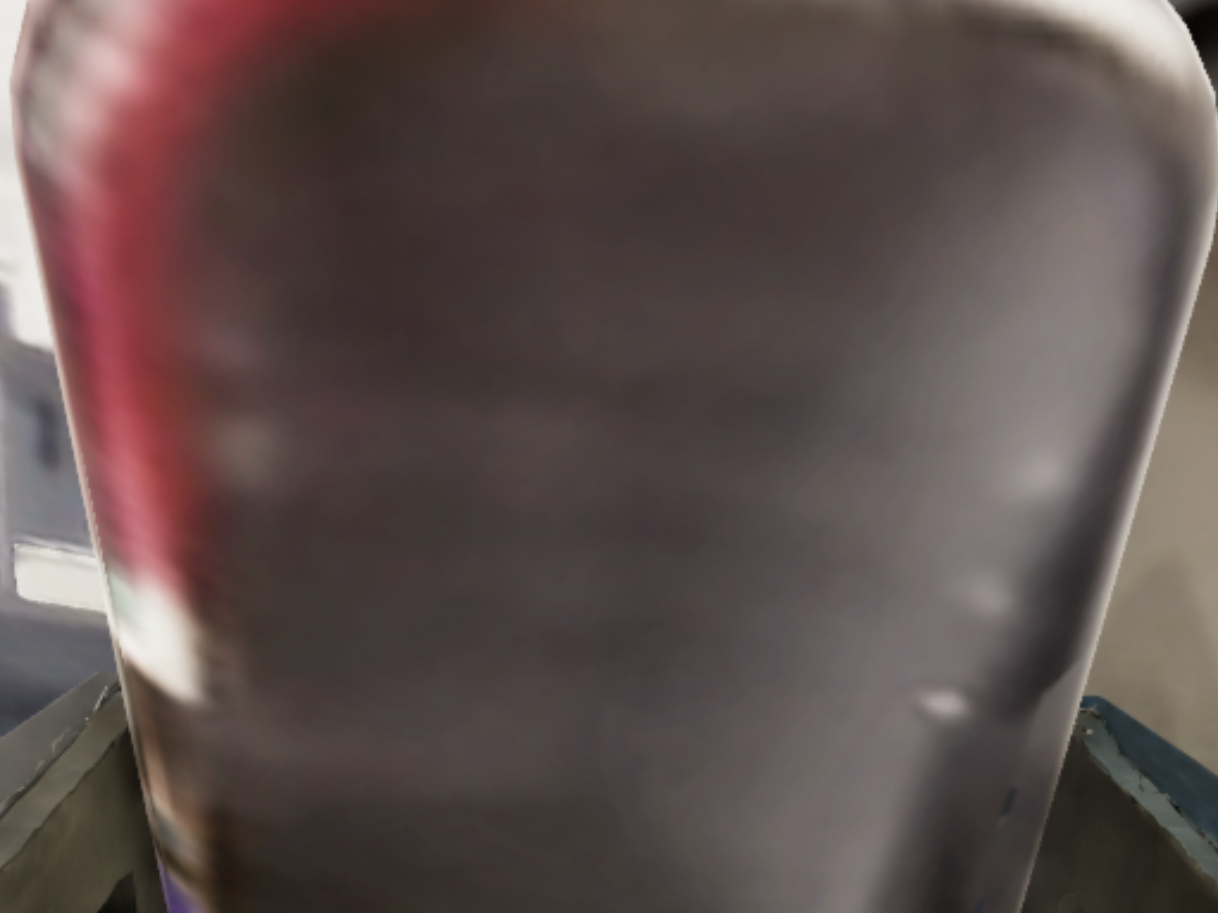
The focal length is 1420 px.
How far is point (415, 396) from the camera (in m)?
0.07
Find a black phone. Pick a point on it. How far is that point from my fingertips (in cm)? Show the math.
Where the fingertips would meet: at (601, 752), depth ≈ 10.1 cm
Black phone: at (620, 389), depth ≈ 6.8 cm
Ahead = object depth - fingertip depth = 6.8 - 10.1 = -3.3 cm
Right of the fingertips ≈ 0.1 cm
Down from the fingertips ≈ -2.1 cm
Total distance = √(ahead² + right² + down²) = √((-3.3)² + 0.1² + (-2.1)²) = 3.9 cm
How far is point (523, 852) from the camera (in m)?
0.09
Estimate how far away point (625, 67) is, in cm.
5.8
